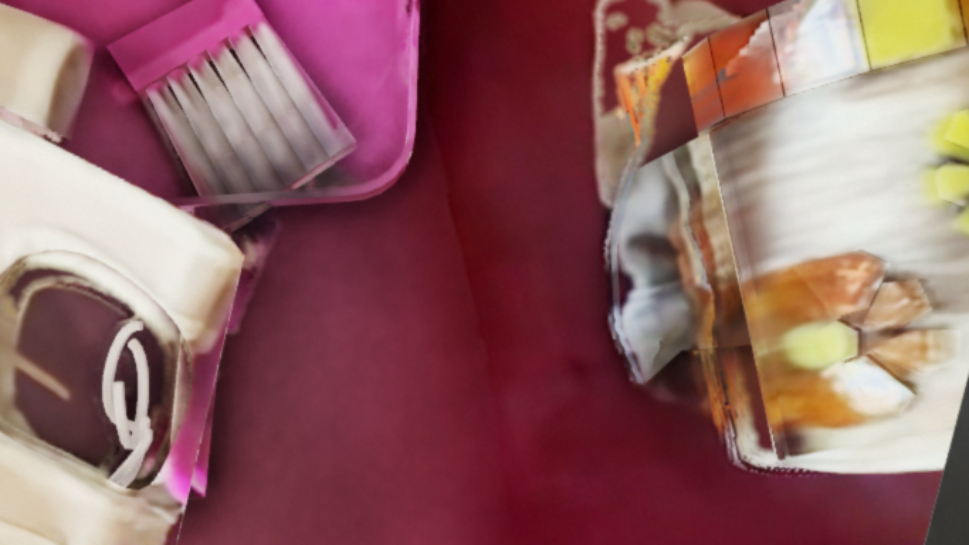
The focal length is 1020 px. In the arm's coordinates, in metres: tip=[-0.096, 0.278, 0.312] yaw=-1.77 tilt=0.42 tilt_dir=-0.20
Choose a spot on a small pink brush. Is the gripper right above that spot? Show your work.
Small pink brush: at (298, 131)
Where the gripper would land: (393, 338)
Gap right in the image ≈ -0.031 m
Gap up in the image ≈ 0.066 m
Image right, in the arm's axes = (cos(yaw), sin(yaw)) = (cos(-1.77), sin(-1.77)) = (-0.198, -0.980)
Image up, in the arm's axes = (-sin(yaw), cos(yaw)) = (0.980, -0.198)
Move = gap right * image right + gap up * image up = -0.031 * (-0.198, -0.980) + 0.066 * (0.980, -0.198) = (0.071, 0.017) m
Goal = tip + move = (-0.096, 0.278) + (0.071, 0.017) = (-0.025, 0.295) m
Distance to move = sqrt(0.071^2 + 0.017^2) = 0.073 m
Lined up (within 0.02 m)? 0.073 >= 0.02, so no
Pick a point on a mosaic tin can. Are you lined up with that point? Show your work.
Mosaic tin can: at (928, 64)
Where the gripper would land: (393, 338)
Gap right in the image ≈ 0.131 m
Gap up in the image ≈ 0.068 m
Image right, in the arm's axes = (cos(yaw), sin(yaw)) = (cos(-1.77), sin(-1.77)) = (-0.198, -0.980)
Image up, in the arm's axes = (-sin(yaw), cos(yaw)) = (0.980, -0.198)
Move = gap right * image right + gap up * image up = 0.131 * (-0.198, -0.980) + 0.068 * (0.980, -0.198) = (0.041, -0.142) m
Goal = tip + move = (-0.096, 0.278) + (0.041, -0.142) = (-0.055, 0.136) m
Distance to move = sqrt(0.041^2 + (-0.142)^2) = 0.148 m
Lined up (within 0.02 m)? 0.148 >= 0.02, so no
